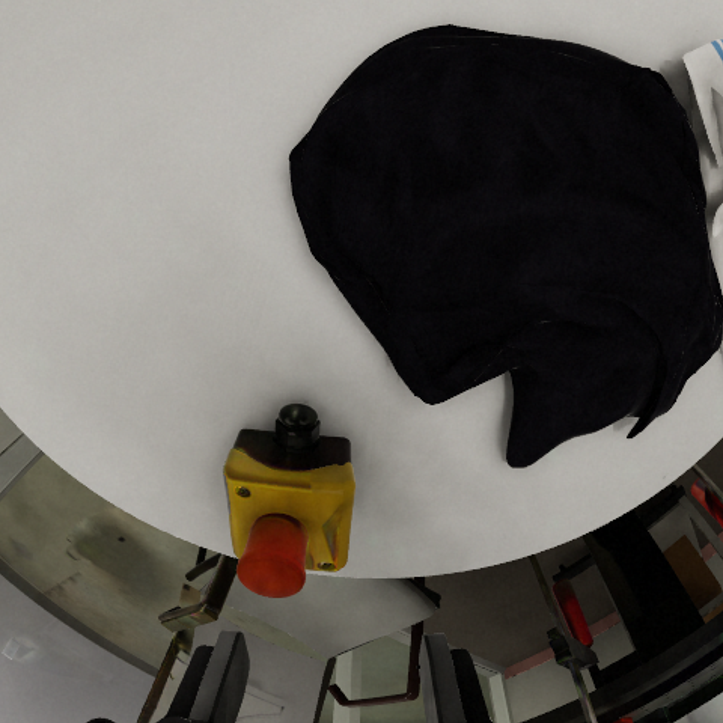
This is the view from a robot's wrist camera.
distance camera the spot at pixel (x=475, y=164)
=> I'd estimate 178 mm.
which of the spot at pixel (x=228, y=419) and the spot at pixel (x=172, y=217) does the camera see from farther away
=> The spot at pixel (x=228, y=419) sits farther back.
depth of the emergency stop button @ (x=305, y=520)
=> I'd say 221 mm.
